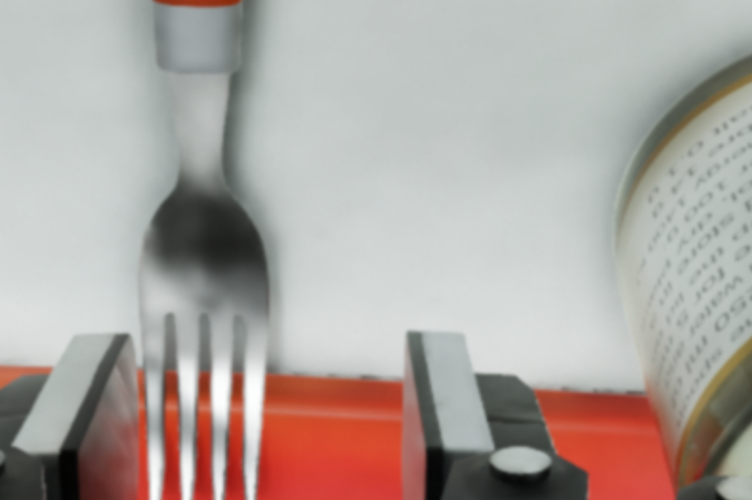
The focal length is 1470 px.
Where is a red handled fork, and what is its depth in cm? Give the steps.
Pixel: (186, 264)
Edge pixels: (141, 246), (262, 246)
Apparent size = 262 − 141 = 121 px
Physical size ≈ 2.2 cm
Distance = focal length × physical size ÷ apparent size = 1470 × 2.2 ÷ 121 = 26.7 cm
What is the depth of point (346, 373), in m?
0.29
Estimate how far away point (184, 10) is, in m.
0.23
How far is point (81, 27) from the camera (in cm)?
24.5
